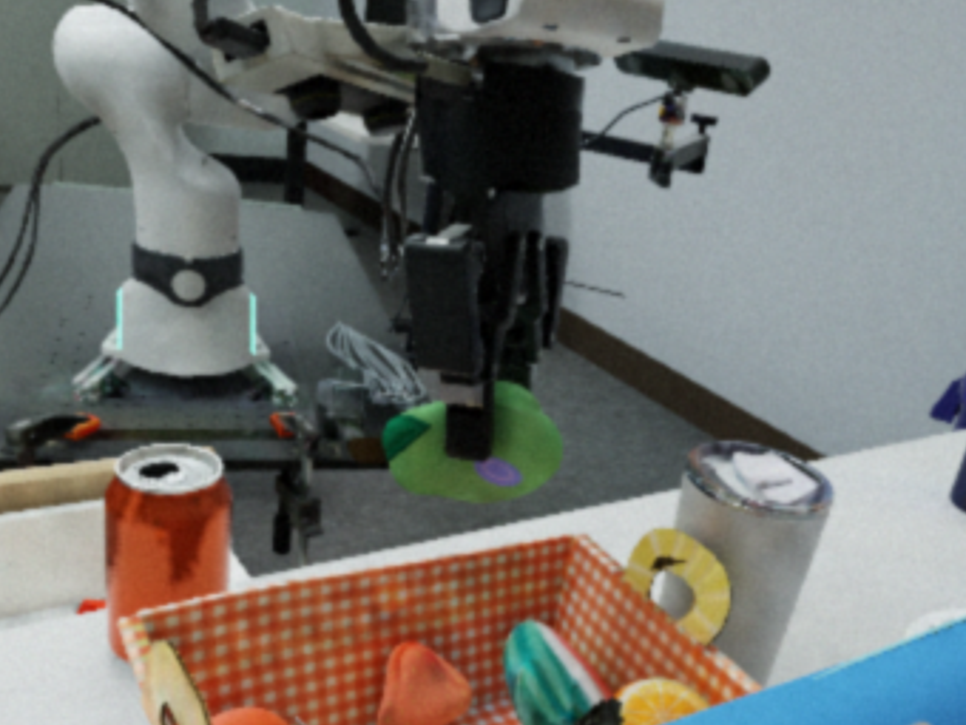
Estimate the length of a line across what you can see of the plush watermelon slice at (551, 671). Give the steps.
Physical size ≈ 4.5 cm
Endpoints: (514, 707), (574, 651)
Apparent size = √((574 - 514)² + (707 - 651)²) = 82 px
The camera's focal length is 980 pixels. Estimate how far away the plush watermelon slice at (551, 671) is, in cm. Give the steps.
Distance from the camera = focal length · physical size / apparent size = 980 · 4.5 / 82 = 53.8 cm
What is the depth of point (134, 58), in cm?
100.1
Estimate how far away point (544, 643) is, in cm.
55.3
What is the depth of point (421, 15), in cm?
40.8
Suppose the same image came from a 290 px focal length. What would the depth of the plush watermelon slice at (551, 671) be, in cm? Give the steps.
Distance from the camera = focal length · physical size / apparent size = 290 · 4.5 / 82 = 15.9 cm
